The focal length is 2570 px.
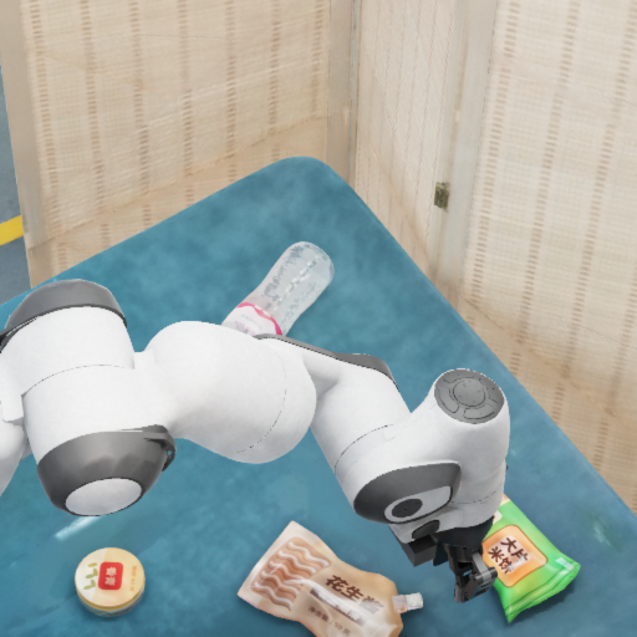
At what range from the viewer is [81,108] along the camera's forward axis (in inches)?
140.00

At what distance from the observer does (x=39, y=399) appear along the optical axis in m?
2.245

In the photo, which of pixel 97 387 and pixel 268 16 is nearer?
pixel 97 387

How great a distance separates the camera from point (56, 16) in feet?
11.176

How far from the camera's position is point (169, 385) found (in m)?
2.261

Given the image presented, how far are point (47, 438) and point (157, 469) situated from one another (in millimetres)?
99

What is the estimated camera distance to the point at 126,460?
7.271 ft

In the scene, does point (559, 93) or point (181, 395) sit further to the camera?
point (559, 93)

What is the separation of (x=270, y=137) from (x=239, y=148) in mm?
47

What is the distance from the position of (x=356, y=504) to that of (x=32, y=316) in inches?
16.69

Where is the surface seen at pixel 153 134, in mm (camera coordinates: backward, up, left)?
(-3630, 259, 232)

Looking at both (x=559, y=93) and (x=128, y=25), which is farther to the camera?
(x=128, y=25)

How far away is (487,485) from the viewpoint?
2.589 m

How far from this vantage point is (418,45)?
3122mm

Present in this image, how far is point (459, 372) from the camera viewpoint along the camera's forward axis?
2536 mm

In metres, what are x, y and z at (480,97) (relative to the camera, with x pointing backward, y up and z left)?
(-2.920, 0.250, -0.184)

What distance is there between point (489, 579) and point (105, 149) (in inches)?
46.41

